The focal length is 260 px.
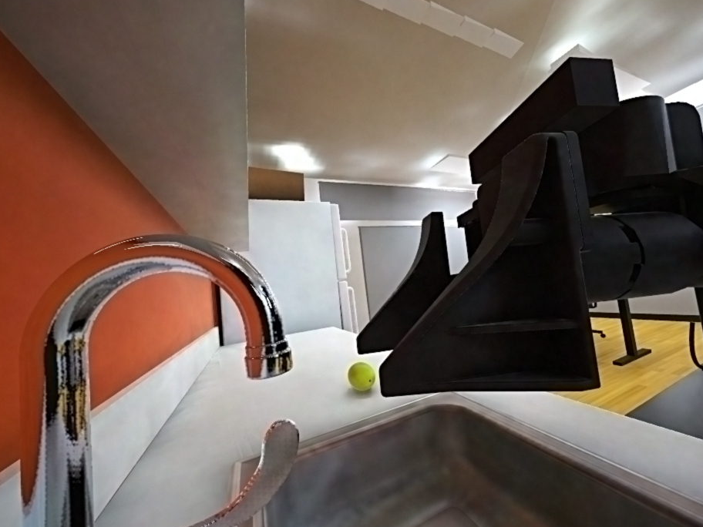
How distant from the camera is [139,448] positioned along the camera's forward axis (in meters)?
0.385

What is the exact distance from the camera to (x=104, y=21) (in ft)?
0.850

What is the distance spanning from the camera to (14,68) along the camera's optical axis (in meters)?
0.267

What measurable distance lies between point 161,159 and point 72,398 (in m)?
0.490

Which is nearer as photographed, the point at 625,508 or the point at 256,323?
the point at 256,323

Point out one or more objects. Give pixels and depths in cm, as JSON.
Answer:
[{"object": "faucet spout", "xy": [66, 355], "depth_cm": 11.5}, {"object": "green lime", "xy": [362, 377], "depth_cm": 49.6}]

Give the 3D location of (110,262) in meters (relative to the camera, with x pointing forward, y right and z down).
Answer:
(0.119, -0.104, 0.000)

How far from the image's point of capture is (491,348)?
4.09 inches

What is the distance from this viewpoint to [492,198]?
0.472 ft

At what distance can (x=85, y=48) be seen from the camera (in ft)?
0.922

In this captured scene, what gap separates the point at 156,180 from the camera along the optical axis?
553 millimetres

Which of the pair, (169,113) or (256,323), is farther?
(169,113)

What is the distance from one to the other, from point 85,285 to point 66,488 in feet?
0.270

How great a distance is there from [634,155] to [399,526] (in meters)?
0.459

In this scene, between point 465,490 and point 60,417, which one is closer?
point 60,417

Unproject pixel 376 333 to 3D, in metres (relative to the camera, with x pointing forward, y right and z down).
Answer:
(0.179, 0.020, 0.051)

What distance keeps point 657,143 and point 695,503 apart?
11.17 inches

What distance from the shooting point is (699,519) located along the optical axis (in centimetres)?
17.1
